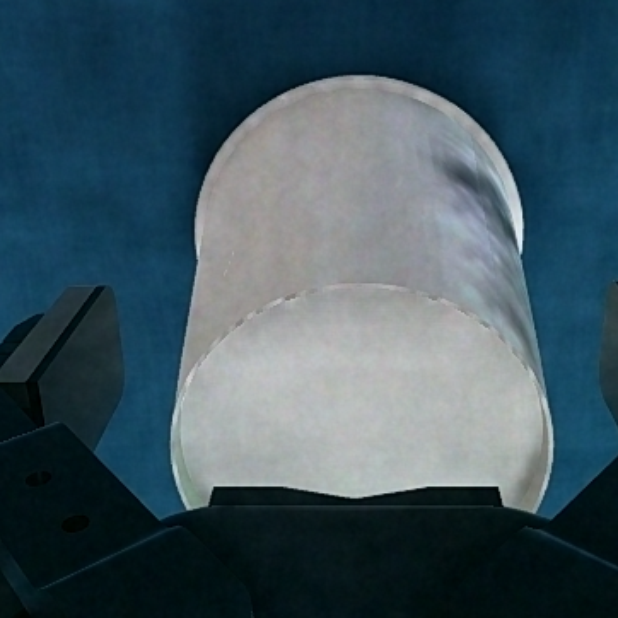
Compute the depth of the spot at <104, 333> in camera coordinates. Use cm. The spot at <104, 333> sits about 14.6 cm away.
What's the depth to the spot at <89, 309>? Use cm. Looks like 13.8 cm.
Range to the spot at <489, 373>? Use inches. Approximately 4.5 in.
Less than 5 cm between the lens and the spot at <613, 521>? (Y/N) N
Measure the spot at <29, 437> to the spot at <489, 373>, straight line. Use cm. My estimate is 5.9 cm.
